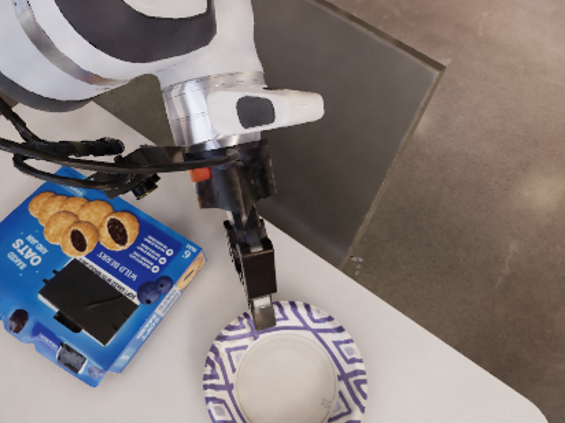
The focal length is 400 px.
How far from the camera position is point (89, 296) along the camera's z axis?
0.383 metres

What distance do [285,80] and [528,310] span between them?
110.4cm

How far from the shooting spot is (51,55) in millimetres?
256

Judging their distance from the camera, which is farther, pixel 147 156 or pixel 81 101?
pixel 81 101

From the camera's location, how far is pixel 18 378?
15.05 inches

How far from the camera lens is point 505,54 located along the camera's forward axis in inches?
73.70

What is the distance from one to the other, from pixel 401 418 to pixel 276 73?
1.758 ft

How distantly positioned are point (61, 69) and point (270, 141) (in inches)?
20.32

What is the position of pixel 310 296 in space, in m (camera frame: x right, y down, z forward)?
(0.031, 0.097, 0.440)

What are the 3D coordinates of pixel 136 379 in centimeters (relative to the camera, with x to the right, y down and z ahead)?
(-14.7, 17.0, 38.7)

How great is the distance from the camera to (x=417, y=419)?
1.252 ft

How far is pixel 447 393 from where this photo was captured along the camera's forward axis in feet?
1.297

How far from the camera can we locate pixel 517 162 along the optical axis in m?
1.551

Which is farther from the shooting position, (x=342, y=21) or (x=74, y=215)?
(x=342, y=21)

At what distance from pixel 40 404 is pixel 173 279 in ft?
0.565

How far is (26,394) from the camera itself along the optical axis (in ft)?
1.231

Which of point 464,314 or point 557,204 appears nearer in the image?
point 464,314
